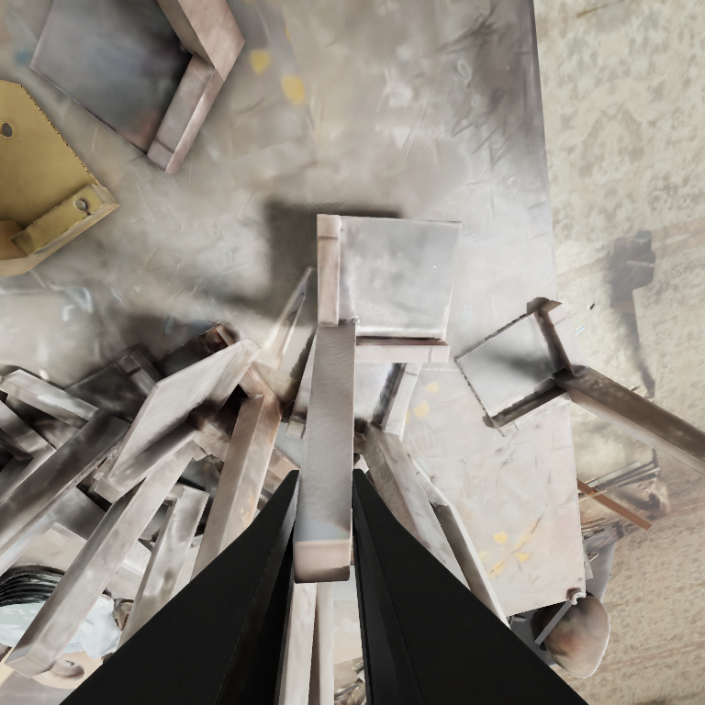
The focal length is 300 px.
* **the metal bracket at column 378, row 274 camera distance:** 245 mm.
* **depth to pixel column 187, row 426:** 283 mm.
* **pixel column 487, row 527 camera range:** 424 mm.
* **pixel column 529, row 156 z distance from camera:** 265 mm.
* **depth margin pixel column 413, row 393 over pixel column 445, row 544:** 153 mm.
* **pixel column 104, row 420 distance from lens:** 309 mm.
* **the metal bracket at column 378, row 274 to pixel column 487, row 527 dist:** 393 mm.
* **pixel column 398, row 163 distance to camera:** 261 mm.
